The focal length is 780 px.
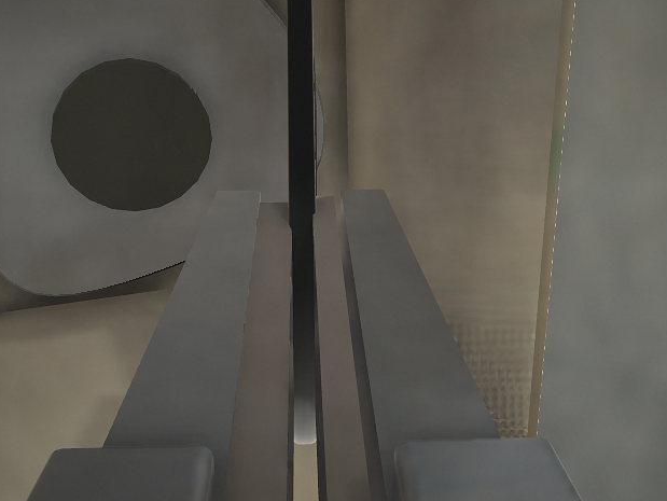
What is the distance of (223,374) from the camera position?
4.6cm

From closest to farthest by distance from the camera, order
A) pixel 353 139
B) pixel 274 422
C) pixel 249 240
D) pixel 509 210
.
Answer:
pixel 274 422 < pixel 249 240 < pixel 509 210 < pixel 353 139

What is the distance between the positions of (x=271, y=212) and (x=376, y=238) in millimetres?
11

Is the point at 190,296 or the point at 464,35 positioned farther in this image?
the point at 464,35

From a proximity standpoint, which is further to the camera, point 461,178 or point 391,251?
point 461,178

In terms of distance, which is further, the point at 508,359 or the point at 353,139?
the point at 353,139

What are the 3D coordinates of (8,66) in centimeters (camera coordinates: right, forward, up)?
(-5.1, 12.1, 2.9)

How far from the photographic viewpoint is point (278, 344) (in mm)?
49

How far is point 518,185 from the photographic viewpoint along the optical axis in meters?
0.082

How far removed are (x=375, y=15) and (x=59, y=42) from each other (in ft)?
0.162

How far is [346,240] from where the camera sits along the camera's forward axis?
0.217 feet

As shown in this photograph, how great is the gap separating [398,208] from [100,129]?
50 millimetres

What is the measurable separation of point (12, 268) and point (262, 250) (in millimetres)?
87

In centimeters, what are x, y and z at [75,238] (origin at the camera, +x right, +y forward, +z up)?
(-4.5, 13.5, 0.2)

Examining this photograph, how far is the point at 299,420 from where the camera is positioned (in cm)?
6.9

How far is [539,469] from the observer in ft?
0.102

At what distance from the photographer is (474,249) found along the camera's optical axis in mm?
96

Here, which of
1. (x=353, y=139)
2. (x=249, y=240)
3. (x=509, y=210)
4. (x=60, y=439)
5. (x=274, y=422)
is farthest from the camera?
(x=353, y=139)

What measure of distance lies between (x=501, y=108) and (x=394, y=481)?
2.29 inches

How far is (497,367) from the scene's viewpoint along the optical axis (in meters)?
0.095

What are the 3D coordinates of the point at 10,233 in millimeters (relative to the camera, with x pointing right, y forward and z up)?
(-55, 132, 3)

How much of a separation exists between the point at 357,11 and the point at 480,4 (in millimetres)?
49

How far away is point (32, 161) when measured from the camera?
12.8cm
